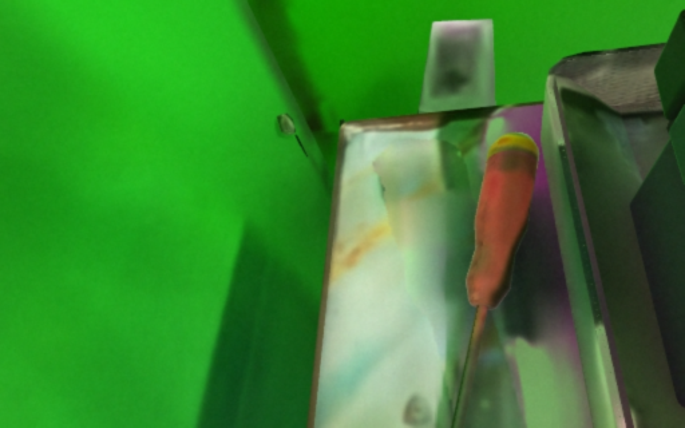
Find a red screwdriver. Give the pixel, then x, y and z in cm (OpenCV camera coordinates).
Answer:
[494, 269], at (7.6, 2.8, 21.6)

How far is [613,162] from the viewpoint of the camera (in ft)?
0.756

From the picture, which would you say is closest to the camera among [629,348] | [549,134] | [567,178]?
[629,348]

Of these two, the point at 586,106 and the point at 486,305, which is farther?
the point at 586,106

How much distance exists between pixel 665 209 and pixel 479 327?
0.312 ft

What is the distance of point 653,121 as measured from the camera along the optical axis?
0.254 meters

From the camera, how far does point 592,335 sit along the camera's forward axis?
180 millimetres

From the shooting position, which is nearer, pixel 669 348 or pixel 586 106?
pixel 669 348

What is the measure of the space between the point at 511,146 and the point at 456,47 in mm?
439

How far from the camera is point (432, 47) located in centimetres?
63.3

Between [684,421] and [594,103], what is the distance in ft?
0.550

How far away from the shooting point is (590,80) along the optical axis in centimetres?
25.3

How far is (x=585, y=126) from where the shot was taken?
0.233 metres

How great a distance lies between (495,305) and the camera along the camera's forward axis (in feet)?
0.705

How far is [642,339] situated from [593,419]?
0.141 feet

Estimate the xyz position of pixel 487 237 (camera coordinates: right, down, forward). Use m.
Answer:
(0.077, 0.012, 0.227)

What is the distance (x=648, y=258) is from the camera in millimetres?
198

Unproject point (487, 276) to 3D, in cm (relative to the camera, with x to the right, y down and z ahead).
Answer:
(7.3, 3.1, 21.5)
